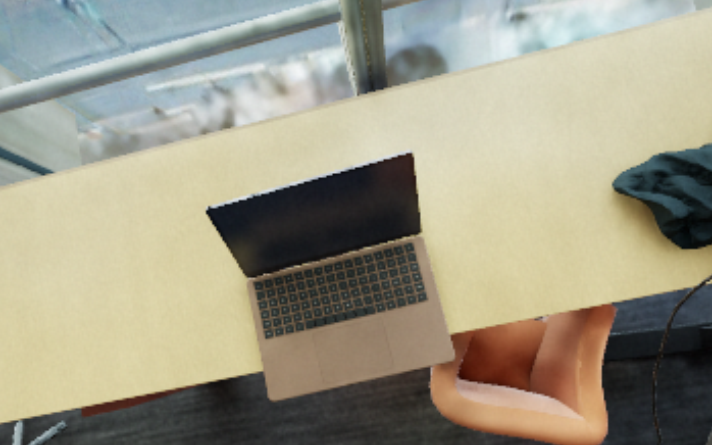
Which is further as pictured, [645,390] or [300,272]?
[645,390]

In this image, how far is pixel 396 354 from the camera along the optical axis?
104.9 centimetres

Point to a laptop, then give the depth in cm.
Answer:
[292,227], 100.5 cm

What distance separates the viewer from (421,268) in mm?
1072

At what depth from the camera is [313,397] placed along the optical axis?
1.789m

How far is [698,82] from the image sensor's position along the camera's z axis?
3.636 feet

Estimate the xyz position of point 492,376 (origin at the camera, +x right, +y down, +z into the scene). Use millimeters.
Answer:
(276, 319, 1297)

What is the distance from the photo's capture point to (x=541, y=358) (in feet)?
4.106

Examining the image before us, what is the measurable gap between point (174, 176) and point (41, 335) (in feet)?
1.295

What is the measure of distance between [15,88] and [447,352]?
861 millimetres

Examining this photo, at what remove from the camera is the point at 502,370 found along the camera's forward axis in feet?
4.241

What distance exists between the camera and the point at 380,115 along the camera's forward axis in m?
1.139

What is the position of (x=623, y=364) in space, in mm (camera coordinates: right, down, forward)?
(720, 389, 1751)

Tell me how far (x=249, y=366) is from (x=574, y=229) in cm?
60.7

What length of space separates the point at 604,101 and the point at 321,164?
1.648 ft

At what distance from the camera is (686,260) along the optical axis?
1059mm

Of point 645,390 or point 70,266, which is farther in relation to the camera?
point 645,390
